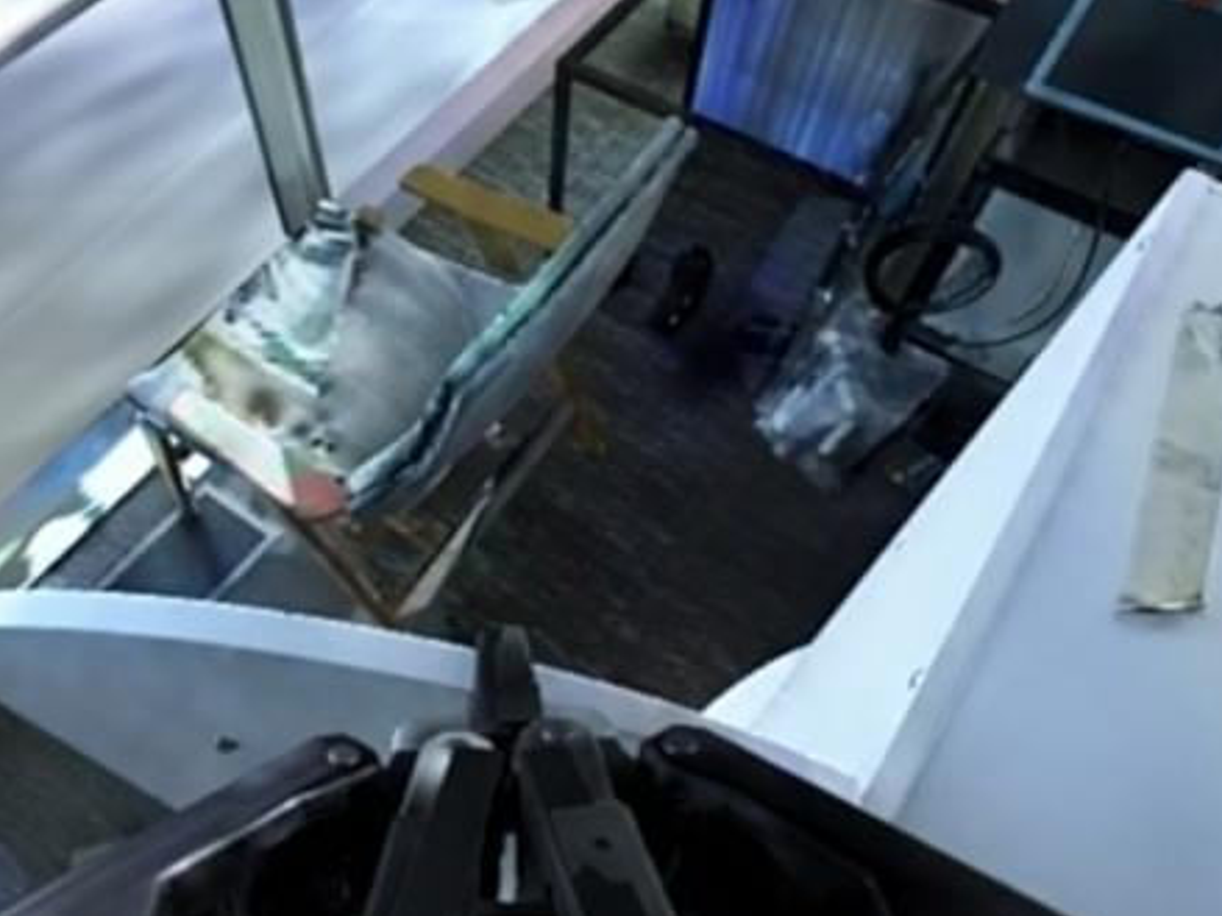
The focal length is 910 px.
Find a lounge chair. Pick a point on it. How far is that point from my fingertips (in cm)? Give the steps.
Where the fingertips would meet: at (503, 675), depth ~ 18.3 cm
Lounge chair: at (352, 324), depth ~ 175.8 cm
Forward = object depth - fingertip depth = 175.8 - 18.3 = 157.5 cm
Right of the fingertips ~ -25.9 cm
Down from the fingertips ~ -46.8 cm
Total distance = sqrt(forward**2 + right**2 + down**2) = sqrt(157.5**2 + (-25.9)**2 + (-46.8)**2) = 166.3 cm
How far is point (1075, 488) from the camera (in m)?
0.264
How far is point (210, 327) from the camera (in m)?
1.764
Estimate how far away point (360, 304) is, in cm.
177.6
